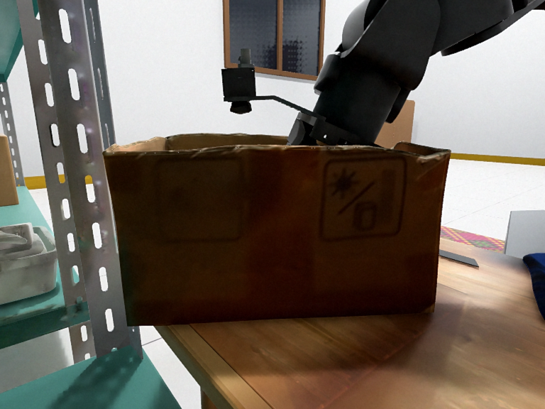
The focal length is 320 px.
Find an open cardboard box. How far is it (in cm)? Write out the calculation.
Position in the image: (348, 229)
Edge pixels: (116, 232), (442, 216)
Apparent span = √((442 - 116)² + (232 - 216)²) = 326 px
Real span ≈ 22.0 cm
Distance from the camera = focal length × real span / apparent span = 320 × 22.0 / 326 = 21.6 cm
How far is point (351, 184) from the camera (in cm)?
21.2
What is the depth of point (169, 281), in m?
0.220
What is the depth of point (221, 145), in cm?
34.2
